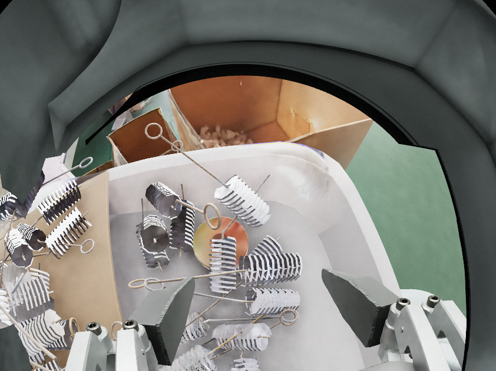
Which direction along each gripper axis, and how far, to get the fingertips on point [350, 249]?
About 3.1 inches to the right, 0.1 inches up and 1.3 inches forward.
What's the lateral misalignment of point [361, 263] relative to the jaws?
3.3 inches to the right, more or less.
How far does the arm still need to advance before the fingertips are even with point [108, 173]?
That'd be 2.0 inches.
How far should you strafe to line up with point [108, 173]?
Something like 5.1 inches to the left.
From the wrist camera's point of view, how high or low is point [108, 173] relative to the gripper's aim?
2.7 inches up.
